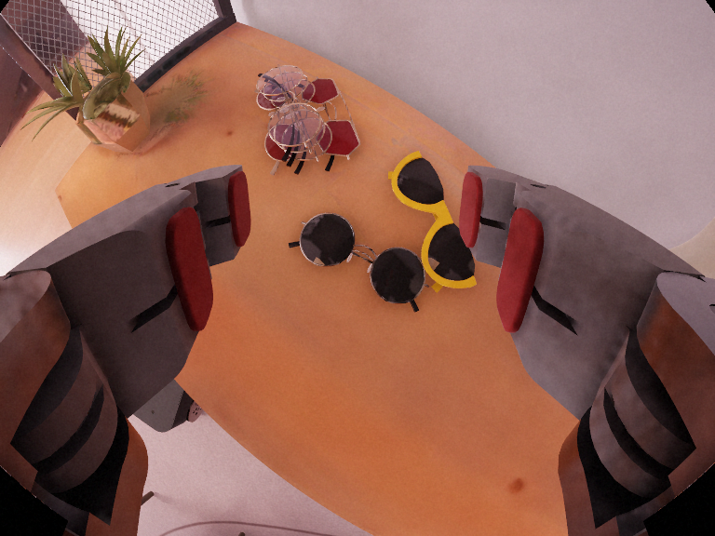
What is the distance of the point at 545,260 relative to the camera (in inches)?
2.23

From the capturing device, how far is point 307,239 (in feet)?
0.878

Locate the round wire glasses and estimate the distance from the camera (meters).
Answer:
(301, 121), 0.252 meters

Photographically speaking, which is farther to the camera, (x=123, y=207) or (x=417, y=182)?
(x=417, y=182)

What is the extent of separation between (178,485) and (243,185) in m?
1.391

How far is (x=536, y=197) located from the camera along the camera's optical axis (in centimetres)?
6.8

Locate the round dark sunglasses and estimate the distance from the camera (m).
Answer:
(386, 274), 0.261 m

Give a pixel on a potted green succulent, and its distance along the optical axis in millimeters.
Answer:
[126, 119], 248 millimeters

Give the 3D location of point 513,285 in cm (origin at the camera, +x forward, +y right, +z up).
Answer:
(7.0, 3.9, -0.4)

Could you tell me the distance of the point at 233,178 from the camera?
111 millimetres

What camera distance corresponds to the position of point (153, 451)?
899mm

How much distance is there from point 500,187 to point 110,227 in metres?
0.118

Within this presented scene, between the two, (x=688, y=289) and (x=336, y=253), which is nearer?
(x=688, y=289)

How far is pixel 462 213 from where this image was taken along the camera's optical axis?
0.444 feet

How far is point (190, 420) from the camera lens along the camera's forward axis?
33.10 inches

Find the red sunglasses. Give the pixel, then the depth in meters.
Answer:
(343, 134), 0.289 meters

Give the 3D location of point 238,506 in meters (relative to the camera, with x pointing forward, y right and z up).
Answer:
(0.877, -0.473, -0.951)

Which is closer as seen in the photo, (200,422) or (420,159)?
(420,159)

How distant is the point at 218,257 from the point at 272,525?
131.0 centimetres

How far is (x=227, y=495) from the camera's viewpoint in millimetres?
885

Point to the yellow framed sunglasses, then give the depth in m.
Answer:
(440, 261), 0.261 m

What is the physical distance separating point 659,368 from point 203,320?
0.303 feet
